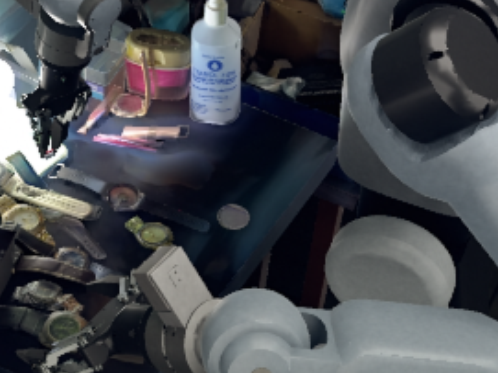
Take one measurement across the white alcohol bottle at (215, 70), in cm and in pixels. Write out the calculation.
True size ~ 6.8 cm
Edge pixels: (191, 70), (240, 70)
Size in pixels = 240 - 191 = 49 px
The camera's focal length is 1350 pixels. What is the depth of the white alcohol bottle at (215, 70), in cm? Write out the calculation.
Depth = focal length * true size / size in pixels = 1350 * 6.8 / 49 = 187.3 cm
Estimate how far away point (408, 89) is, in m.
1.084
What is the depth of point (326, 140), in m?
1.962
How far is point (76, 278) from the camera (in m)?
1.709
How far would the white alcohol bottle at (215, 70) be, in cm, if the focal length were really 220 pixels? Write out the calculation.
Depth = focal length * true size / size in pixels = 220 * 6.8 / 49 = 30.5 cm
